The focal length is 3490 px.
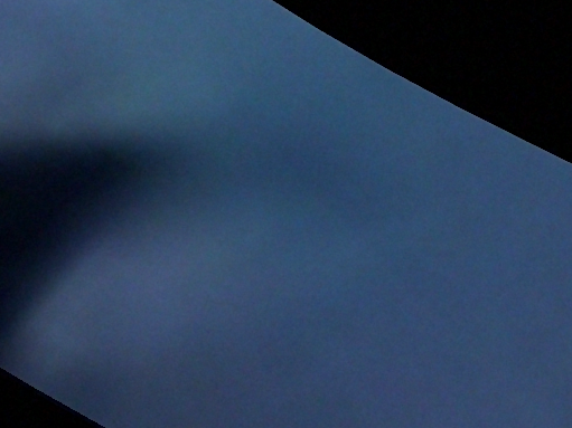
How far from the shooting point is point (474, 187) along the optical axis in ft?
1.99

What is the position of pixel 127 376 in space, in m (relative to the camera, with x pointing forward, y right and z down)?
(0.583, -0.027, 0.027)

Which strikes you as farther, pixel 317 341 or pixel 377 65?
pixel 377 65

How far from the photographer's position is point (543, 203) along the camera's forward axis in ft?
1.98

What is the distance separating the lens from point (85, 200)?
1.993 feet

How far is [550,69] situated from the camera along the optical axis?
631 mm

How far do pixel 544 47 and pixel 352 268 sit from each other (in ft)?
0.21

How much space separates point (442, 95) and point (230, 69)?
39mm

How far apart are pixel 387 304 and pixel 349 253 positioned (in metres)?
0.01

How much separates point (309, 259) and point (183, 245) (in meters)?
0.02

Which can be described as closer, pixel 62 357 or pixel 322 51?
pixel 62 357

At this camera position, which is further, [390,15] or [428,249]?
[390,15]

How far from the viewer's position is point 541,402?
578mm

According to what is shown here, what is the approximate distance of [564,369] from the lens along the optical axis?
58.2 centimetres

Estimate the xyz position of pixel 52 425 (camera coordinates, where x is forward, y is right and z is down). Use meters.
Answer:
(0.585, -0.039, 0.035)

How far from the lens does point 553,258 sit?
1.958 feet

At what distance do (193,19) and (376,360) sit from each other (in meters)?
0.08

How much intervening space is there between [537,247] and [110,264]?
0.07 meters

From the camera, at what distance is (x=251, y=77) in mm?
624

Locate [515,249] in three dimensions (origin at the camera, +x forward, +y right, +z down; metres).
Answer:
(0.598, 0.039, 0.006)

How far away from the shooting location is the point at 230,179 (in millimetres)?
609
